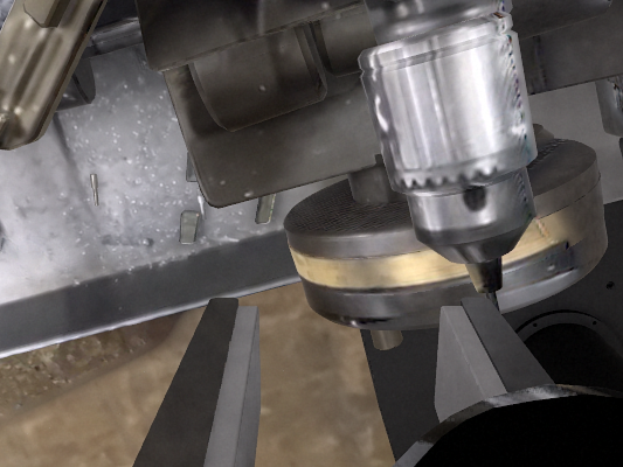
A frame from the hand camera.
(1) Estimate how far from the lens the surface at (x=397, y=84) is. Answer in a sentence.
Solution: The surface at (x=397, y=84) sits about 19.4 centimeters away.
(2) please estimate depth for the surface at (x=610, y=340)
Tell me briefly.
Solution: 106.4 centimeters from the camera.
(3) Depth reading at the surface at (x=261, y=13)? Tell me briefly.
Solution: Depth: 24.5 centimeters.
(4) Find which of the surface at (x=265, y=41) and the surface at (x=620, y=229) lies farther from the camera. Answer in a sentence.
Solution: The surface at (x=620, y=229) is deeper.
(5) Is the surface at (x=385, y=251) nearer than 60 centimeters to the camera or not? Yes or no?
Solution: Yes
